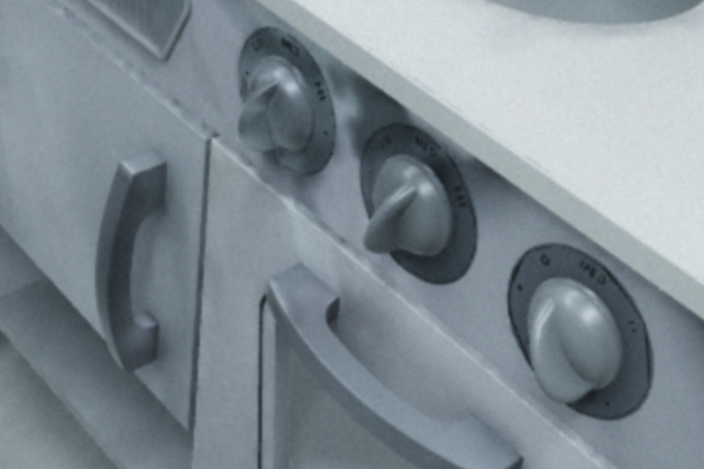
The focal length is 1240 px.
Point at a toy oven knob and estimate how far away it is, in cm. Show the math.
Position in the image: (563, 369)
Endpoints: (551, 279), (589, 392)
Apparent size = √((589 − 551)² + (392 − 279)²) = 119 px
Physical size ≈ 3.6 cm
Depth = focal length × physical size ÷ apparent size = 1240 × 3.6 ÷ 119 = 37.5 cm
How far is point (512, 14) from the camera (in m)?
0.457
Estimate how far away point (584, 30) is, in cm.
45.5
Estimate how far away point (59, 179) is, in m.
0.643
